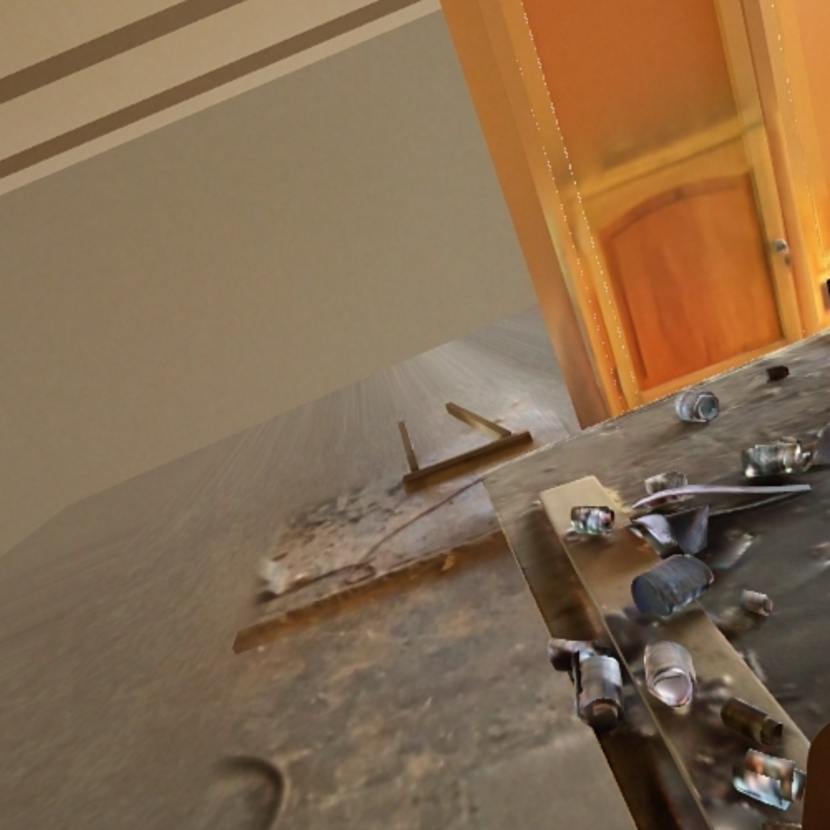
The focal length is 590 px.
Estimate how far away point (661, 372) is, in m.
1.541
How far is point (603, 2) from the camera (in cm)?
128.5
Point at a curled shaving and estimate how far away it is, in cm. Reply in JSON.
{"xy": [598, 681], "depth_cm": 25.6}
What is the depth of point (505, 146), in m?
1.511
